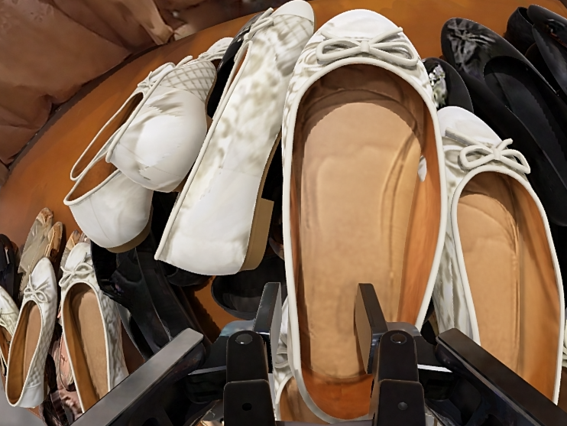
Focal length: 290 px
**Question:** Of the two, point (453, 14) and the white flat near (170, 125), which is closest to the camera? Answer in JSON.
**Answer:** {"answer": "white flat near (170, 125)"}

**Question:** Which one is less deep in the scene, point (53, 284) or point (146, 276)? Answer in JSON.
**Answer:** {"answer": "point (146, 276)"}

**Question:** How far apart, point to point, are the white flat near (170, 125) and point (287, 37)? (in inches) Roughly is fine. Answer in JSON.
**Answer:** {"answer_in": 4}

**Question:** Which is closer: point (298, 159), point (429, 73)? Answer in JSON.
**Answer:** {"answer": "point (298, 159)"}

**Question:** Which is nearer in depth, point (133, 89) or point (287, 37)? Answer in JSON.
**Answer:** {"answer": "point (287, 37)"}

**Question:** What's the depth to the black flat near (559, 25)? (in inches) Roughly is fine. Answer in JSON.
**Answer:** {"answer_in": 6}

